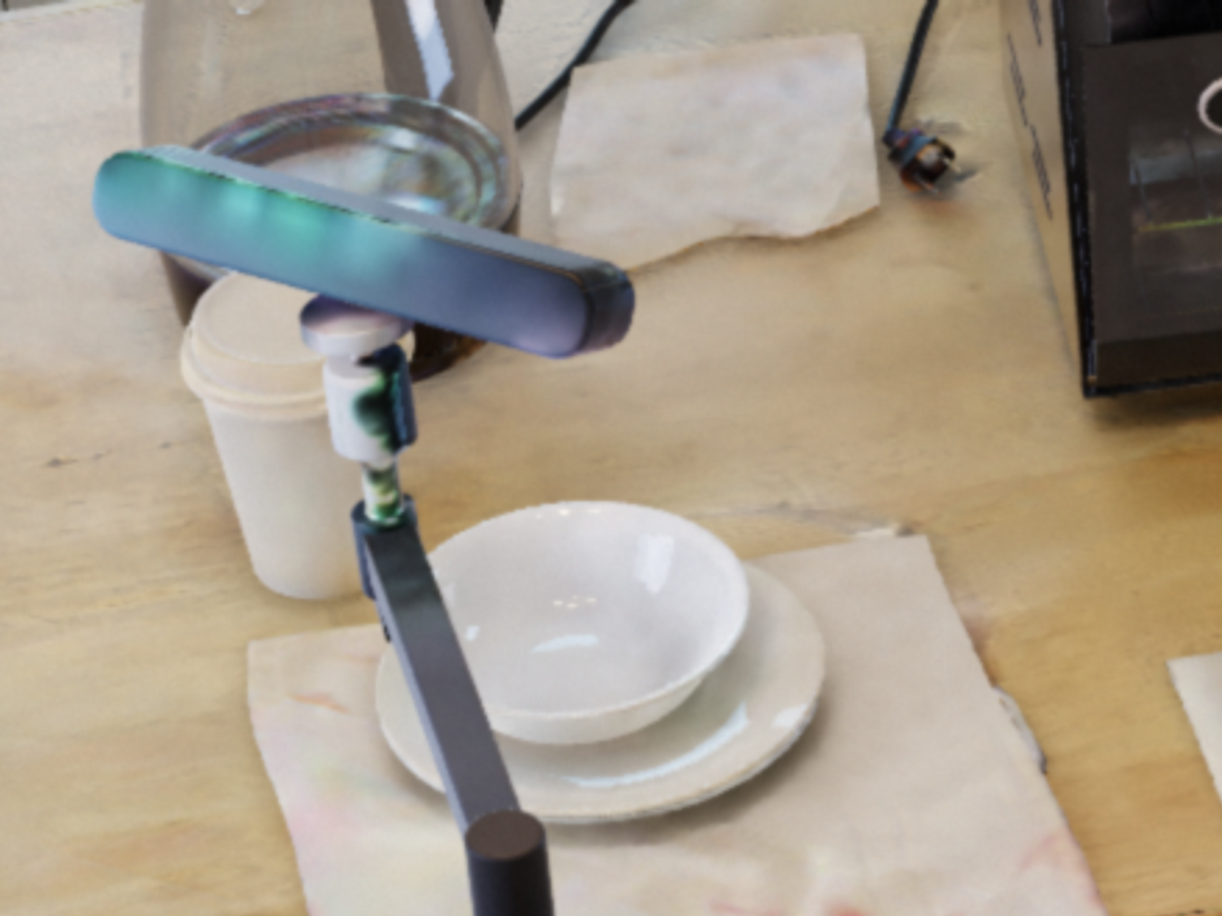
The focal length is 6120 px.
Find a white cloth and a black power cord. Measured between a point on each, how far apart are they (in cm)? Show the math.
White cloth: at (658, 165), depth ≈ 264.6 cm
Black power cord: at (917, 171), depth ≈ 261.4 cm
Offset in the image plane ≈ 11.0 cm
Depth offset = 264.6 - 261.4 = 3.2 cm
Straight-line distance = sqrt(offset in the image plane^2 + depth offset^2) = sqrt(11.0^2 + 3.2^2) = 11.5 cm
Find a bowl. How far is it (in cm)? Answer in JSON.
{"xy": [661, 591], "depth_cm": 238.2}
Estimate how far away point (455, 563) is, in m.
2.379
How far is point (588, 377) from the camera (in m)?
2.536
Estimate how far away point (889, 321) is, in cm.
254.7
